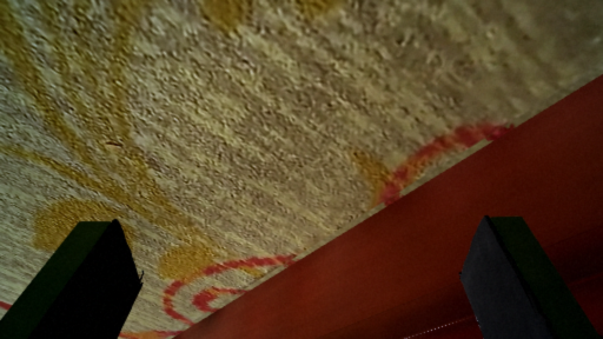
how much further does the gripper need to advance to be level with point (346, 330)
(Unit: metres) Only counting the approach direction, point (346, 330) is forward of the fingertip plane by 0.043 m.
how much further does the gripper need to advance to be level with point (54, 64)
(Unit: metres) Only counting the approach direction, point (54, 64) is forward of the fingertip plane by 0.112 m.
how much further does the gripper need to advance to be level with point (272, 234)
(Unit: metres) Only counting the approach direction, point (272, 234) is forward of the fingertip plane by 0.122 m.
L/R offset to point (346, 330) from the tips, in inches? The left/right displacement of point (346, 330) relative to the tool tip is 1.1 in right.
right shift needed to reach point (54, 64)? No
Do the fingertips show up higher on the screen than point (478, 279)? Yes.
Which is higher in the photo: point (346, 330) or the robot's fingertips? The robot's fingertips are higher in the photo.
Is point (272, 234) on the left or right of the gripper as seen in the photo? Aligning the TCP with point (272, 234) requires a shift to the left.
